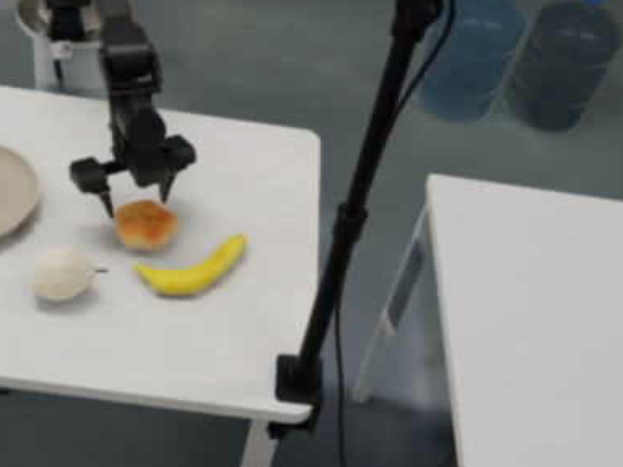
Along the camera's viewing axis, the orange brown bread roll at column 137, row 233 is 1.25 meters out.
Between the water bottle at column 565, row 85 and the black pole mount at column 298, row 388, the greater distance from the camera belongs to the water bottle.
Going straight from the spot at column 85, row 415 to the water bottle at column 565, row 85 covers 1.87 meters.
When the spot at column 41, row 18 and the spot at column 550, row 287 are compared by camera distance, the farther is the spot at column 41, row 18.
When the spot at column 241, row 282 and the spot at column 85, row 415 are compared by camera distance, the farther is the spot at column 85, row 415.
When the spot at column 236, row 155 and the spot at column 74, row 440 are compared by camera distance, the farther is the spot at column 74, row 440.
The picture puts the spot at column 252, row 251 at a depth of 1.32 meters.
